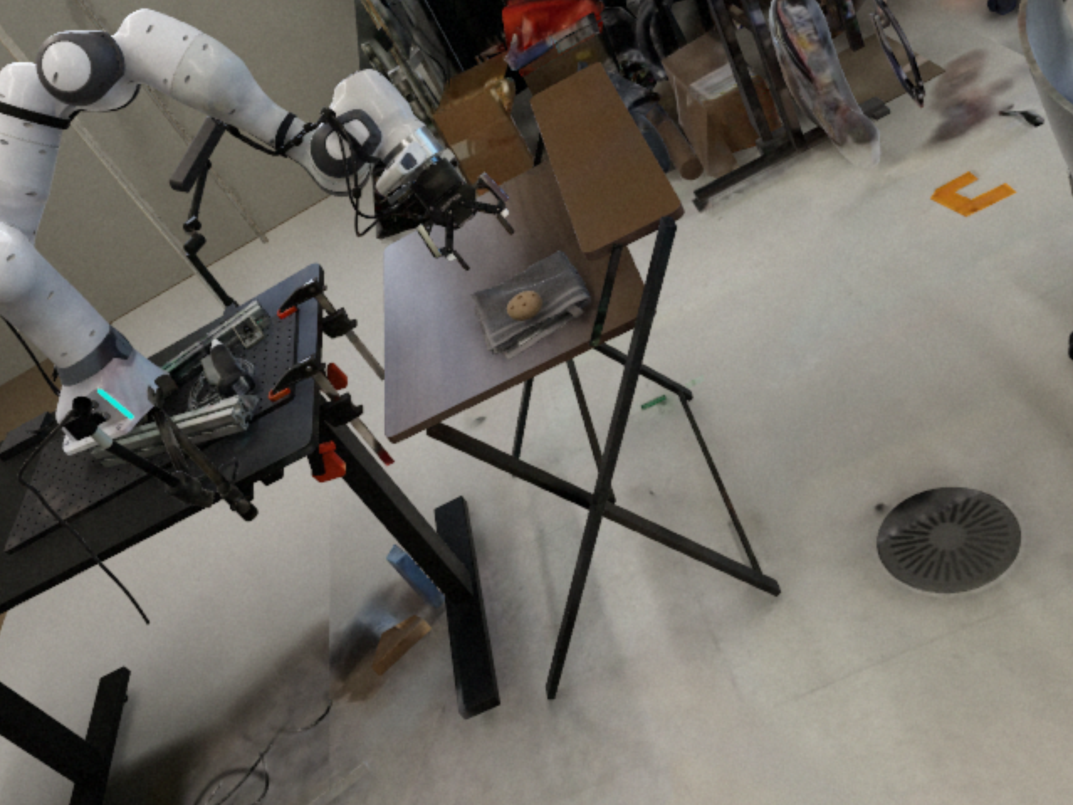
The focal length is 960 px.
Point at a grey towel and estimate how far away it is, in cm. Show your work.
Location: (568, 288)
Opposite edges: (482, 331), (583, 280)
Size in the image = √((583 − 482)² + (331 − 280)²) = 113 px
True size ≈ 18.4 cm
Distance = focal length × true size / size in the image = 960 × 18.4 / 113 = 156.3 cm
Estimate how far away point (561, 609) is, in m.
1.995
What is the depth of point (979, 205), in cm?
223.7
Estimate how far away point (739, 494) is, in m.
1.979
